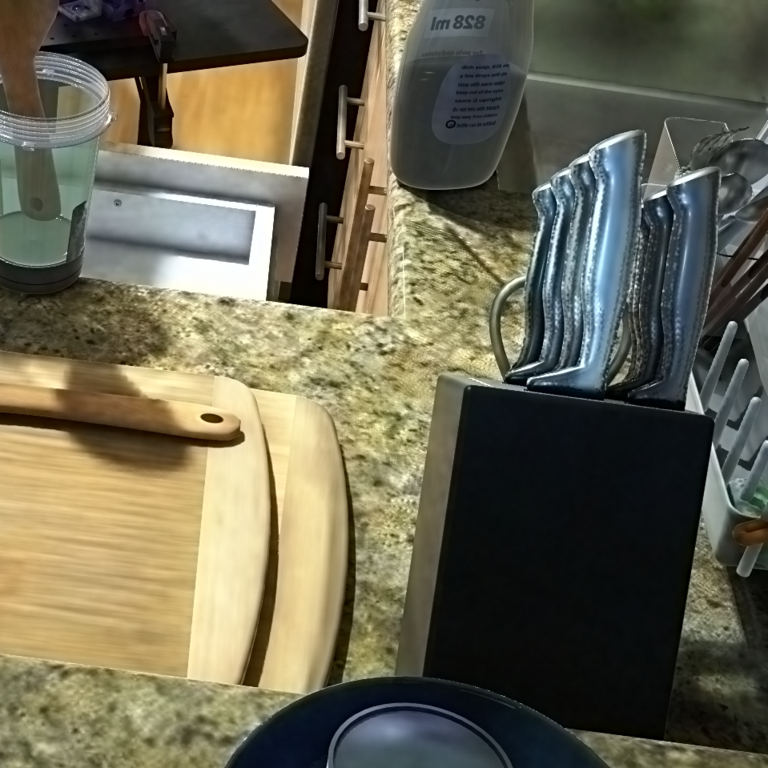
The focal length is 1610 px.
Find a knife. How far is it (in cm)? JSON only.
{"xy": [697, 272], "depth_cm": 82.3}
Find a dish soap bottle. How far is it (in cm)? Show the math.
Pixel: (472, 93)
Edges: (396, 78), (520, 103)
Apparent span = √((520 - 396)² + (103 - 78)²) = 126 px
True span ≈ 10.9 cm
Depth = focal length · true span / apparent span = 1610 · 10.9 / 126 = 139.3 cm
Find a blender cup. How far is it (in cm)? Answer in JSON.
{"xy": [56, 176], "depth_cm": 112.4}
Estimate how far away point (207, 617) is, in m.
0.921
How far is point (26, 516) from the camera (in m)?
0.967
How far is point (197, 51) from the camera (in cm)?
176.7
